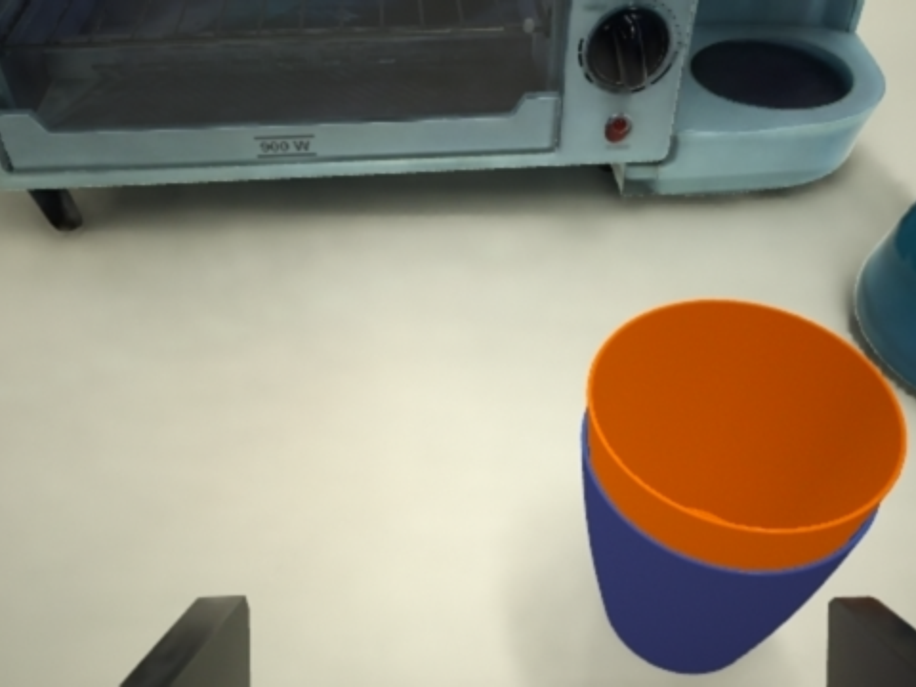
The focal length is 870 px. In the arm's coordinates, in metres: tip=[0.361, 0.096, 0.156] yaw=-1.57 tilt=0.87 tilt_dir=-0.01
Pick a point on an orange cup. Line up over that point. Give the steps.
Orange cup: pixel (686, 401)
Where the gripper would land: below the picture
Error right in the picture ≈ 0.054 m
Error up in the picture ≈ 0.108 m
Picture right, in the arm's axes = (cos(yaw), sin(yaw)) = (cos(-1.57), sin(-1.57)) = (0.001, -1.000)
Picture up, in the arm's axes = (-sin(yaw), cos(yaw)) = (1.000, 0.001)
Move = error right × picture right + error up × picture up = 0.054 × (0.001, -1.000) + 0.108 × (1.000, 0.001) = (0.108, -0.054) m
Goal = tip + move = (0.361, 0.096) + (0.108, -0.054) = (0.469, 0.042) m
Length of the move = √(0.108² + (-0.054)²) = 0.121 m
Lined up before the move (within 0.02 m)? 0.121 ≥ 0.02, so no
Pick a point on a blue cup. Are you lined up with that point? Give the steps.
Blue cup: pixel (728, 605)
Where the gripper would land: below the picture
Error right in the picture ≈ 0.053 m
Error up in the picture ≈ 0.039 m
Picture right, in the arm's axes = (cos(yaw), sin(yaw)) = (cos(-1.57), sin(-1.57)) = (0.001, -1.000)
Picture up, in the arm's axes = (-sin(yaw), cos(yaw)) = (1.000, 0.001)
Move = error right × picture right + error up × picture up = 0.053 × (0.001, -1.000) + 0.039 × (1.000, 0.001) = (0.039, -0.053) m
Goal = tip + move = (0.361, 0.096) + (0.039, -0.053) = (0.400, 0.043) m
Length of the move = √(0.039² + (-0.053)²) = 0.066 m
Lined up (within 0.02 m)? 0.066 ≥ 0.02, so no
